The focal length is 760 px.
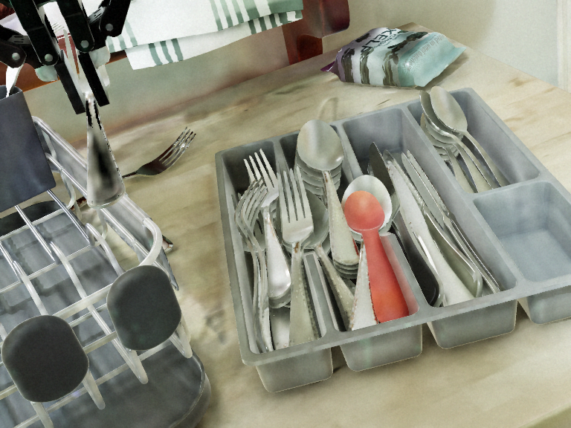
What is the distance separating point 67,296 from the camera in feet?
2.056

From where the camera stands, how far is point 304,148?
0.708 metres

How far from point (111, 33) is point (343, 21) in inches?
18.64

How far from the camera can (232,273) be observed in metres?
0.563

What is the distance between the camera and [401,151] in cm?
74.8

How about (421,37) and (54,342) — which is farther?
(421,37)

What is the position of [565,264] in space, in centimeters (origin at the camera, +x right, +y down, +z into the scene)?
(20.6, 3.7, 55.8)

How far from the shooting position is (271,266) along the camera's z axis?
60.1cm

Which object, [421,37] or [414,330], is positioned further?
[421,37]

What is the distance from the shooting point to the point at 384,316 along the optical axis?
523 mm

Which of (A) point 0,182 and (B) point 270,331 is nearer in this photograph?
(B) point 270,331

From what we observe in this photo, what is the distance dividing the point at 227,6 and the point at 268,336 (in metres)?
0.400

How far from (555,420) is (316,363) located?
0.150 m

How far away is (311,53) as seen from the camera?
1020 mm

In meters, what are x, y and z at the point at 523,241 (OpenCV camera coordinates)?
(0.184, 0.022, 0.590)

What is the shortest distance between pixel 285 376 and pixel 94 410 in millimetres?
131

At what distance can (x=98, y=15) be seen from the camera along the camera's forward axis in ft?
1.531
